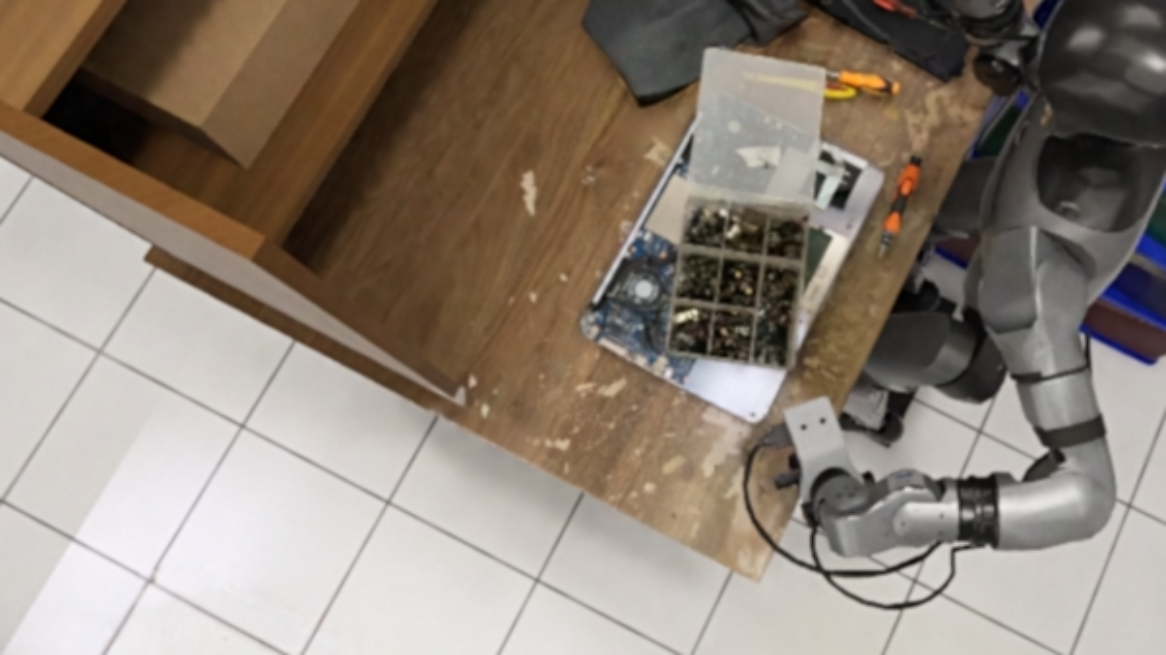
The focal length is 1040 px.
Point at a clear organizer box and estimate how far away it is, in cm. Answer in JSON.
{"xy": [771, 146], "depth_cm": 122.9}
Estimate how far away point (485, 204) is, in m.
1.222
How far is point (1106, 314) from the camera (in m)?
1.919
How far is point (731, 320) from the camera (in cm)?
117.7
